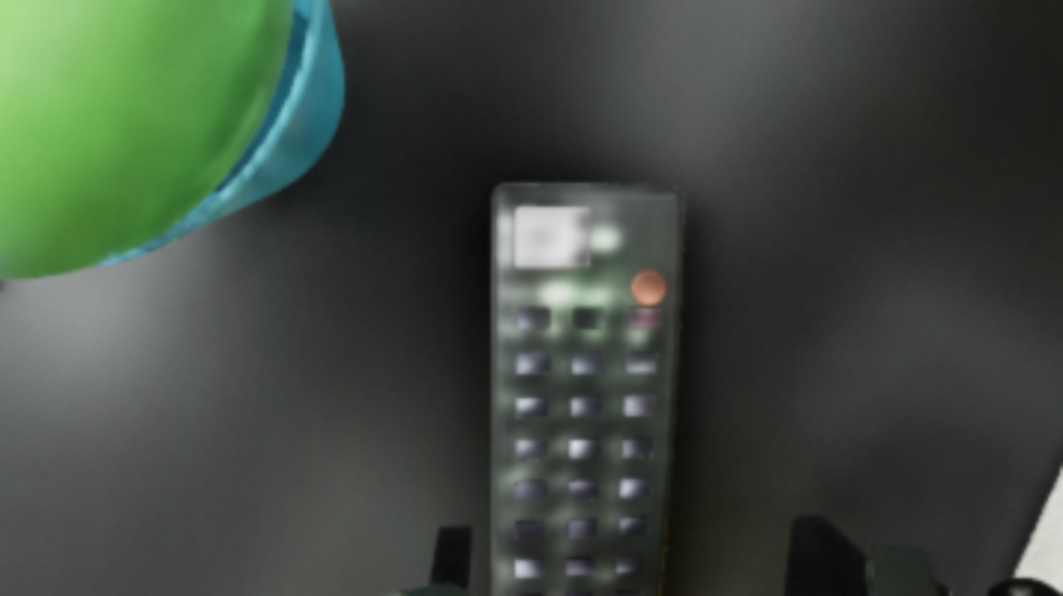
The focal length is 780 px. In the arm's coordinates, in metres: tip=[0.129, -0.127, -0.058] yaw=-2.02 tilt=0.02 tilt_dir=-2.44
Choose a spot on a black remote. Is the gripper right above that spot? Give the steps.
Black remote: pixel (573, 381)
Where the gripper would land: (614, 514)
Gap right in the picture ≈ -0.011 m
Gap up in the picture ≈ 0.034 m
Picture right, in the arm's axes = (cos(yaw), sin(yaw)) = (cos(-2.02), sin(-2.02)) = (-0.434, -0.901)
Picture up, in the arm's axes = (-sin(yaw), cos(yaw)) = (0.901, -0.434)
Move = gap right · picture right + gap up · picture up = -0.011 · (-0.434, -0.901) + 0.034 · (0.901, -0.434) = (0.035, -0.005) m
New position = tip + move = (0.129, -0.127) + (0.035, -0.005) = (0.164, -0.132) m
Length of the move = √(0.035² + (-0.005)²) = 0.035 m
Lined up (within 0.02 m)? 0.035 ≥ 0.02, so no
